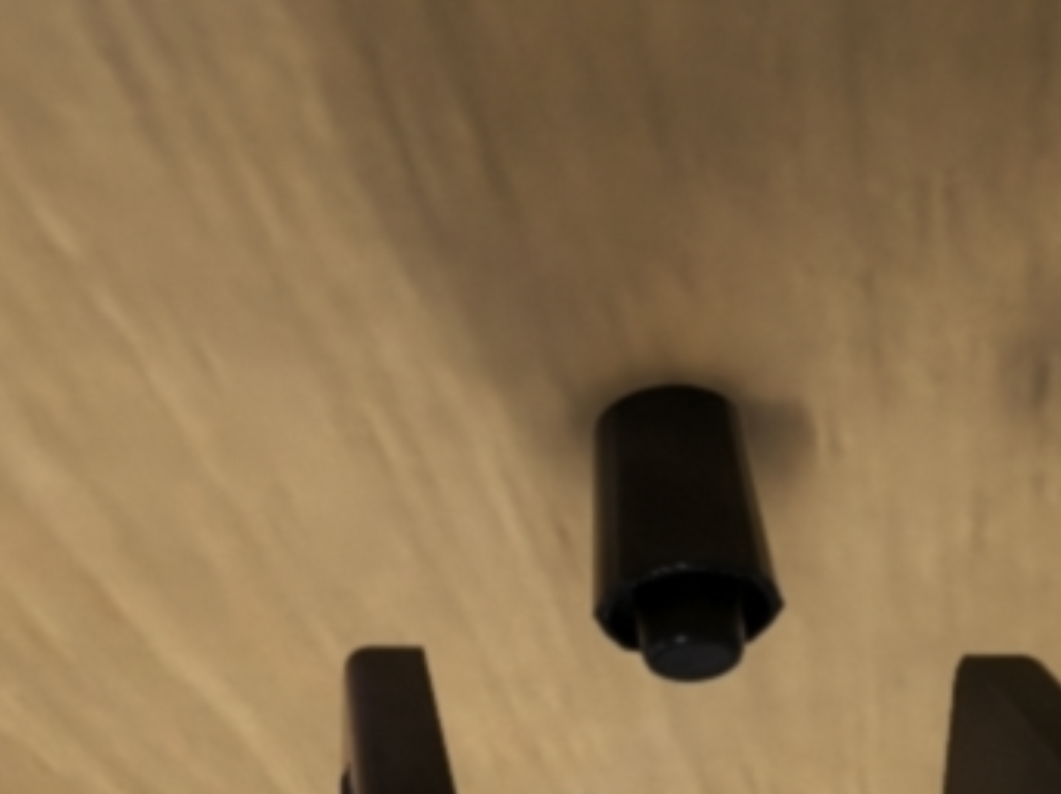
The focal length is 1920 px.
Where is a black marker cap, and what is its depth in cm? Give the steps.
Pixel: (656, 559)
Edges: (688, 385), (688, 682)
Apparent size = 682 − 385 = 297 px
Physical size ≈ 3.0 cm
Depth = focal length × physical size / apparent size = 1920 × 3.0 / 297 = 19.4 cm
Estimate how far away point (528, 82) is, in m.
0.164
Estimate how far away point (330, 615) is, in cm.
23.4
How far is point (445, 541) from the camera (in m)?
0.221
